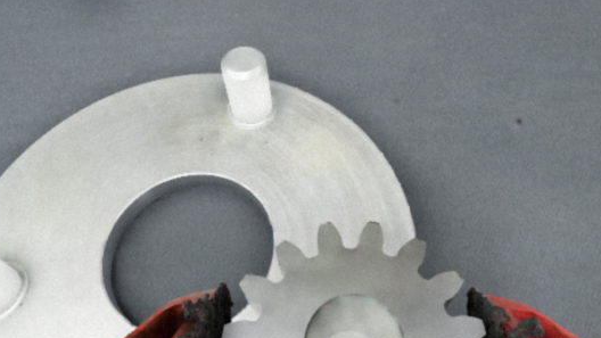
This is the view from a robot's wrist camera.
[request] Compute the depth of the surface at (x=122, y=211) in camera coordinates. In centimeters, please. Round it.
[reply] 16 centimeters
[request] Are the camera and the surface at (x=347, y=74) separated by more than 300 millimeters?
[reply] Nope
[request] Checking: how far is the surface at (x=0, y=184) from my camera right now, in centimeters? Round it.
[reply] 17 centimeters
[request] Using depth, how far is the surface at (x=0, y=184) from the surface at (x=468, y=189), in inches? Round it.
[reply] 6 inches
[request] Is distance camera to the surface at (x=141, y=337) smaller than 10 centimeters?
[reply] Yep
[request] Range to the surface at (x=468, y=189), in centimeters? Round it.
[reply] 17 centimeters
